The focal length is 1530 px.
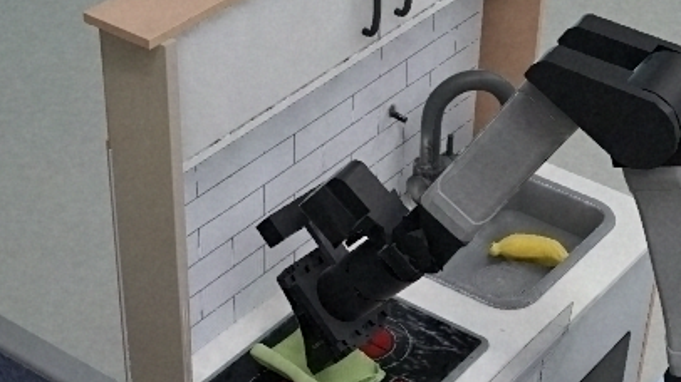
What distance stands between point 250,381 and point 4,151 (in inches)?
67.26

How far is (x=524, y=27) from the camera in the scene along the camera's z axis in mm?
1771

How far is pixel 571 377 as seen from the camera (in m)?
1.703

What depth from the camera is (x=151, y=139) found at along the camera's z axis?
1.289m

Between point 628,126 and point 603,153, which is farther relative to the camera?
point 603,153

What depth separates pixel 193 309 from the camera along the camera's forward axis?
5.021ft

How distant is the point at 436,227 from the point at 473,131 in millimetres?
613

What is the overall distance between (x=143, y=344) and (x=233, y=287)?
6.33 inches

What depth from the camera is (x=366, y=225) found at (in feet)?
4.426

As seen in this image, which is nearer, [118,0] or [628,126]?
[628,126]

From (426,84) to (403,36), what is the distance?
0.329 ft

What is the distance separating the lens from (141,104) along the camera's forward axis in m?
1.277

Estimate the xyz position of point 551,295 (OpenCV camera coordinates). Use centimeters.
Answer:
(22.8, 11.3, 164.9)

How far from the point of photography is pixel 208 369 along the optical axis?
1.541m

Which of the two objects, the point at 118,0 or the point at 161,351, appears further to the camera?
the point at 161,351

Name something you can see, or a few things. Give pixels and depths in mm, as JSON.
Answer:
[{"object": "yellow banana", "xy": [549, 253], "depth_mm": 1791}]

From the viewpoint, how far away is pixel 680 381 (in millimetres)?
1240

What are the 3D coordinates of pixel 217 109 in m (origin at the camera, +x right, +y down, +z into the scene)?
(-0.107, -0.070, 1.331)
